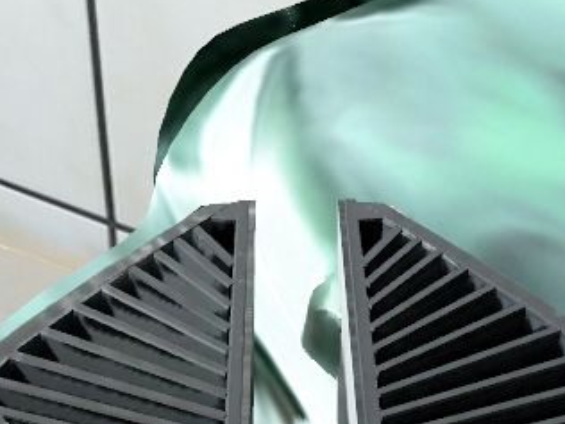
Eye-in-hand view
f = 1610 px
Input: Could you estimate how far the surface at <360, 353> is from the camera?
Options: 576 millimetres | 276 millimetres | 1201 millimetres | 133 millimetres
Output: 133 millimetres
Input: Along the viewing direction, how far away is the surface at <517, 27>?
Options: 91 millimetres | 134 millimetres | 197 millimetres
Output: 197 millimetres
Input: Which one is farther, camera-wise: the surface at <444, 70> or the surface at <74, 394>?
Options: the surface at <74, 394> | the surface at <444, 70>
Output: the surface at <444, 70>
